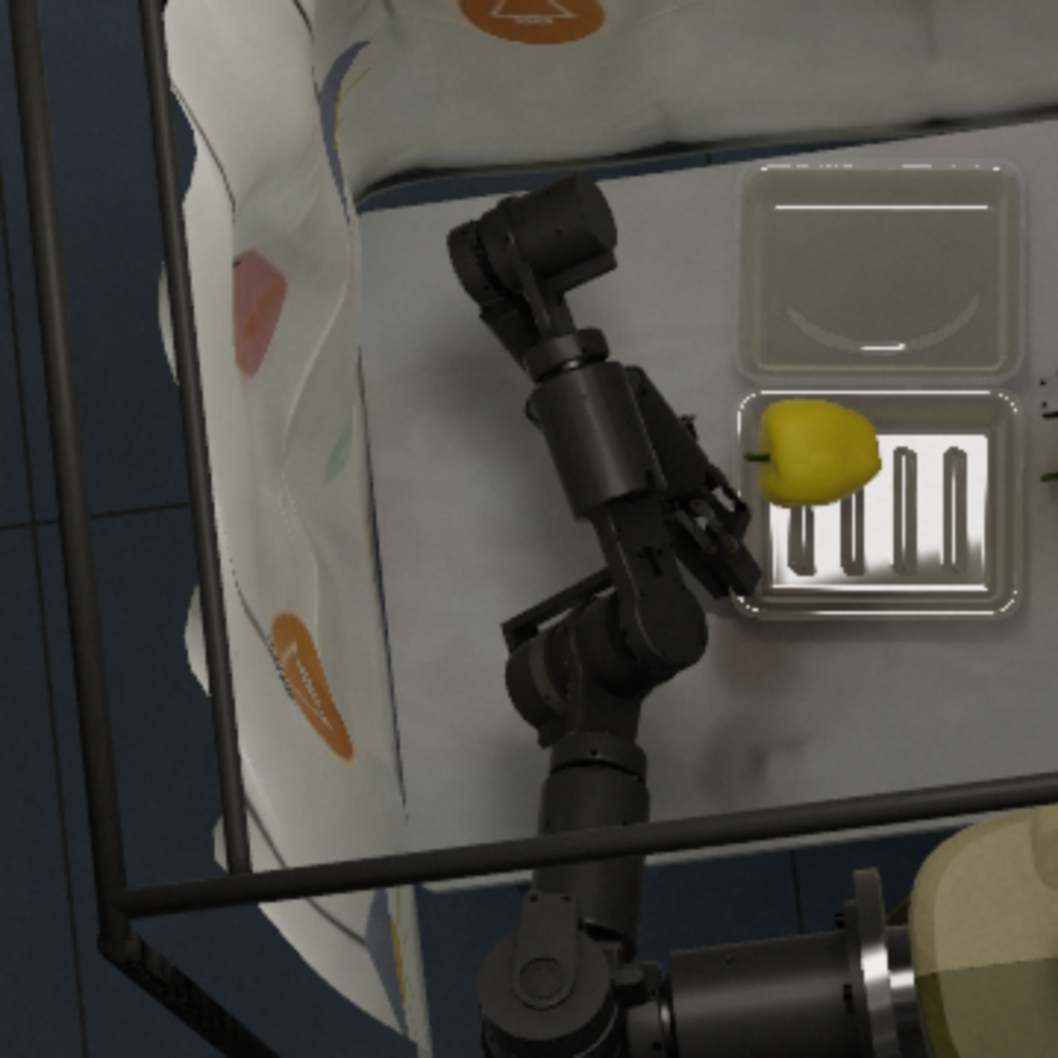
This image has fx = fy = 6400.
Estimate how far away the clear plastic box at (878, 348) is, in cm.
463.7
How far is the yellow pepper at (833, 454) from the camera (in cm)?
453.7
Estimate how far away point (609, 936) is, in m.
4.153
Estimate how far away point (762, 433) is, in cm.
454.1
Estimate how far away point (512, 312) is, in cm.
432.0
